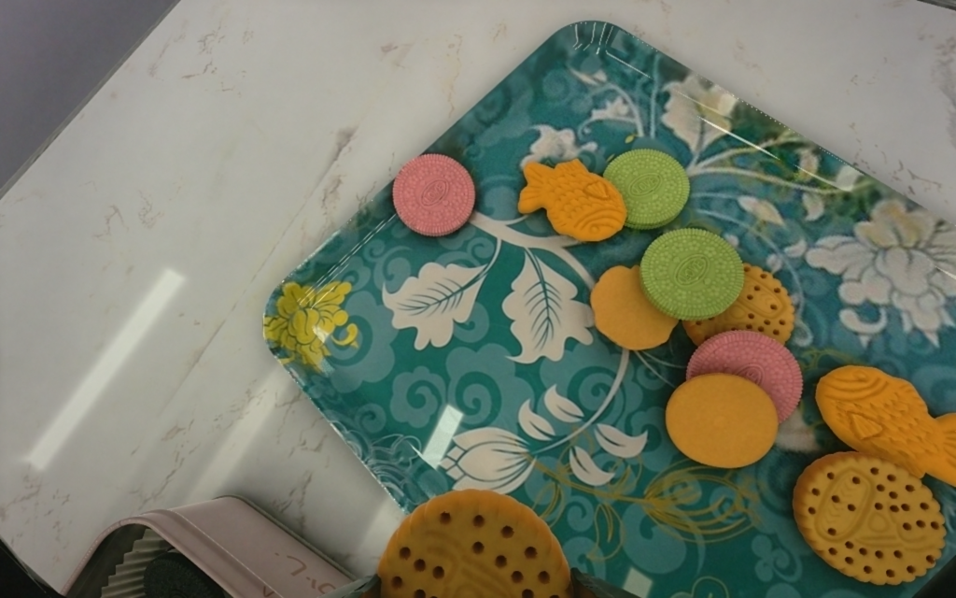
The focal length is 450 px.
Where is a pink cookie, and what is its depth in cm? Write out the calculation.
Position in the image: (421, 194)
Edge pixels: (393, 195), (475, 195)
Span in pixels = 475 - 393 = 82 px
Actual span ≈ 4.4 cm
Distance from the camera = focal length · actual span / span in pixels = 450 · 4.4 / 82 = 24.1 cm
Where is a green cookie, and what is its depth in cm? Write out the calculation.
Position in the image: (663, 190)
Edge pixels: (633, 150), (666, 224)
Span in pixels = √((666 - 633)² + (224 - 150)²) = 81 px
Actual span ≈ 4.5 cm
Distance from the camera = focal length · actual span / span in pixels = 450 · 4.5 / 81 = 25.0 cm
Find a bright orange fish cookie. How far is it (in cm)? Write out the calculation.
Position in the image: (595, 198)
Edge pixels: (523, 172), (622, 225)
Span in pixels = √((622 - 523)² + (225 - 172)²) = 112 px
Actual span ≈ 6.2 cm
Distance from the camera = focal length · actual span / span in pixels = 450 · 6.2 / 112 = 24.9 cm
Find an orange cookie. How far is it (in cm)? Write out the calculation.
Position in the image: (850, 520)
Edge pixels: (834, 567), (904, 467)
Span in pixels = √((904 - 834)² + (567 - 467)²) = 122 px
Actual span ≈ 4.8 cm
Distance from the camera = focal length · actual span / span in pixels = 450 · 4.8 / 122 = 17.7 cm
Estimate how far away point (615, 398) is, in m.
0.215
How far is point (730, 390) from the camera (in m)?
0.188
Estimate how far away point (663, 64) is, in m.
0.255
